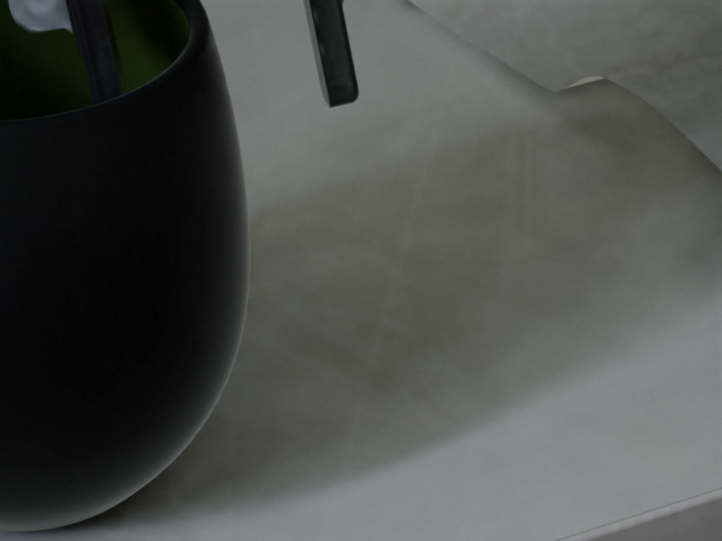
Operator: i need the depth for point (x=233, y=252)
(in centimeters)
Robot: I'd estimate 45.9 cm.
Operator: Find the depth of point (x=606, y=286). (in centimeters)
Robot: The depth is 57.9 cm.
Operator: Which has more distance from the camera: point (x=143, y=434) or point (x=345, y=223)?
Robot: Point (x=345, y=223) sits farther back.
